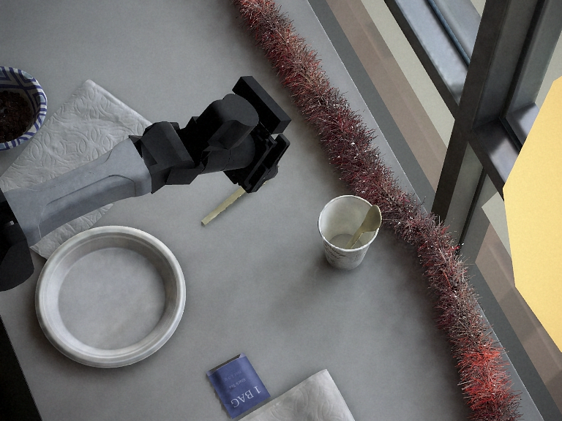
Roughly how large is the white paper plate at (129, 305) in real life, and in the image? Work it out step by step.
Physical span ≈ 22.3 cm
Endpoints: (35, 296), (185, 296)
Apparent span = 185 − 35 = 150 px
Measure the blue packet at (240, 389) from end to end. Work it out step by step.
Physical span ≈ 8.0 cm
Endpoints: (224, 361), (251, 407)
Apparent span = √((251 − 224)² + (407 − 361)²) = 53 px
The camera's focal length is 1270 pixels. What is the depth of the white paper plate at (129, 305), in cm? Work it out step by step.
Depth = focal length × physical span ÷ apparent span = 1270 × 22.3 ÷ 150 = 188.8 cm
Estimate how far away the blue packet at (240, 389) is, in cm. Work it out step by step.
Depth = focal length × physical span ÷ apparent span = 1270 × 8.0 ÷ 53 = 191.7 cm
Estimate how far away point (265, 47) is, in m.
2.074
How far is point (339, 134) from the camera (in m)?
1.982
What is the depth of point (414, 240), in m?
1.919
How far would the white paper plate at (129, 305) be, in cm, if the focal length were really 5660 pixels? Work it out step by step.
Depth = focal length × physical span ÷ apparent span = 5660 × 22.3 ÷ 150 = 841.5 cm
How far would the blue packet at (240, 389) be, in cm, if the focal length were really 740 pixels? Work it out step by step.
Depth = focal length × physical span ÷ apparent span = 740 × 8.0 ÷ 53 = 111.7 cm
